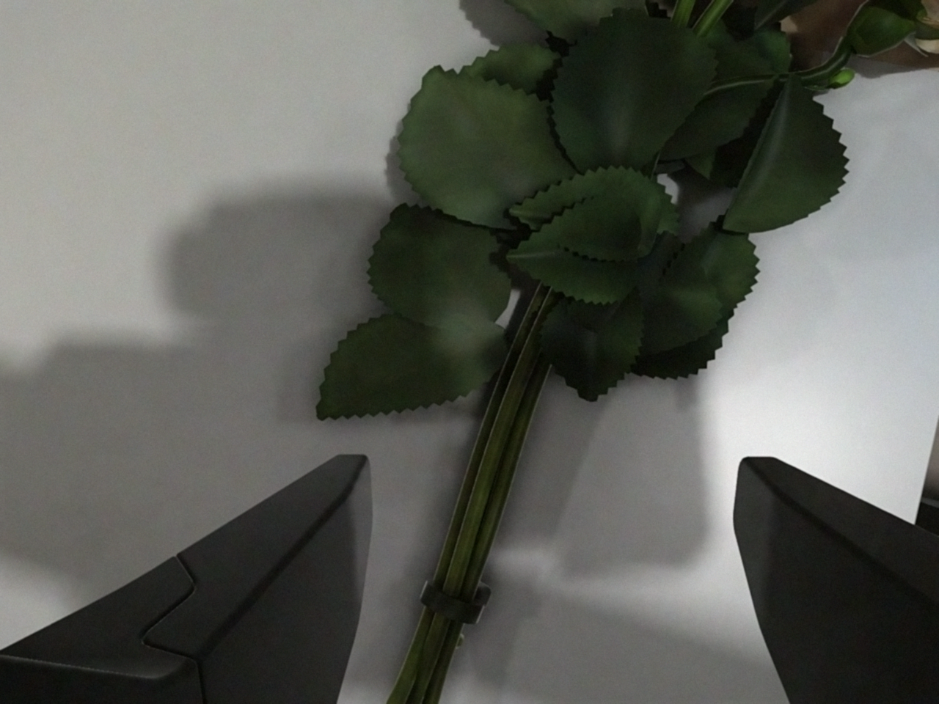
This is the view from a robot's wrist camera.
The Euclidean distance from the gripper fingertips to point (144,156) is 8 inches.
Relative to my fingers, point (131,223) is on my left.
Only counting the approach direction, point (604,29) is forward of the fingertip plane by 5 inches.
Getting the TCP in line with point (604,29) takes 1 inch right and 2 inches up.
